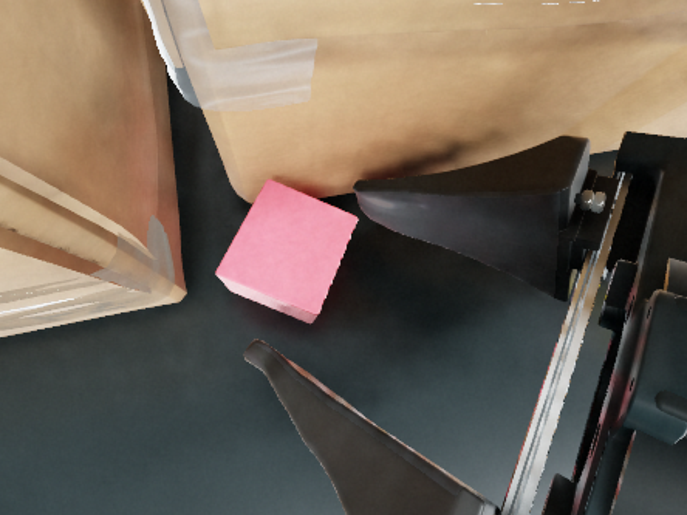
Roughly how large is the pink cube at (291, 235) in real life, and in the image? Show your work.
True size ≈ 4.2 cm
Endpoints: (262, 304), (308, 196)
Size in the image = sqrt((308 - 262)^2 + (304 - 196)^2) = 117 px
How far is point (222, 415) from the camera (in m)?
0.14
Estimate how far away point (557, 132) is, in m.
0.16
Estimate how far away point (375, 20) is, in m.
0.07
